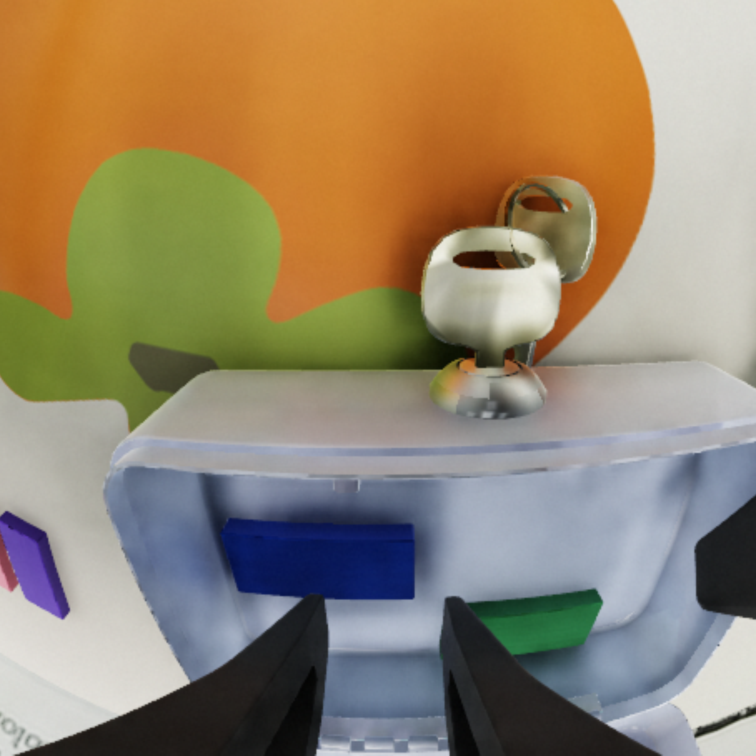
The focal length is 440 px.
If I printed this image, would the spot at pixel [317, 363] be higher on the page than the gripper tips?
Yes
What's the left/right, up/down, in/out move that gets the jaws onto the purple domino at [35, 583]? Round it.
Left by 13 centimetres, down by 4 centimetres and forward by 2 centimetres
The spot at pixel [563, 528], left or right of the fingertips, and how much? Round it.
Right by 4 centimetres
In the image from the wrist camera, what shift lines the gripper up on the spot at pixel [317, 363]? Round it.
Left by 1 centimetre and up by 5 centimetres
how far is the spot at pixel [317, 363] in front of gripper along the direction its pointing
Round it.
Roughly 2 centimetres
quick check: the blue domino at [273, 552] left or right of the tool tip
Left
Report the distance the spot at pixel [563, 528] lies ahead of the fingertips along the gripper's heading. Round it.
Roughly 2 centimetres
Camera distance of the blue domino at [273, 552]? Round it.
Roughly 9 centimetres
